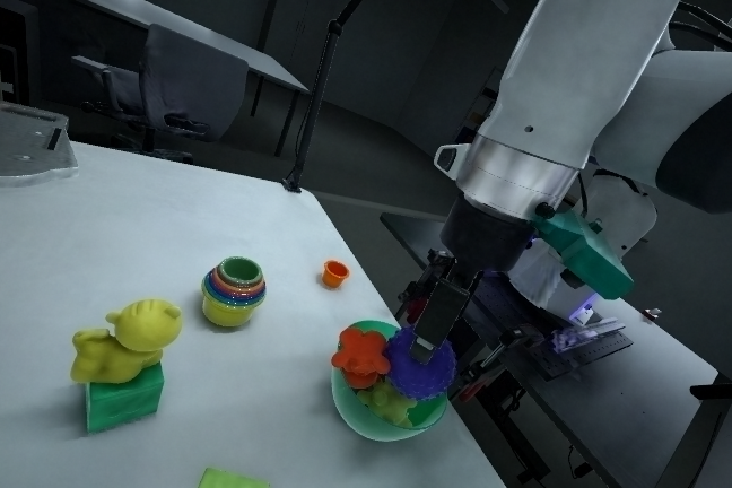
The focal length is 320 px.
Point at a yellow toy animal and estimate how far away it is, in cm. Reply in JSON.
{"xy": [139, 334], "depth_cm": 25.2}
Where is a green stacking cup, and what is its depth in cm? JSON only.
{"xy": [236, 270], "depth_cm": 45.2}
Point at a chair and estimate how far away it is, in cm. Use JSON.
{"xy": [184, 101], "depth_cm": 142.6}
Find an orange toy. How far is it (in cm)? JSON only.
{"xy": [368, 348], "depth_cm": 36.4}
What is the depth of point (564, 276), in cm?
24.6
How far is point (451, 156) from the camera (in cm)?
31.0
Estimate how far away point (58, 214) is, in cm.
46.8
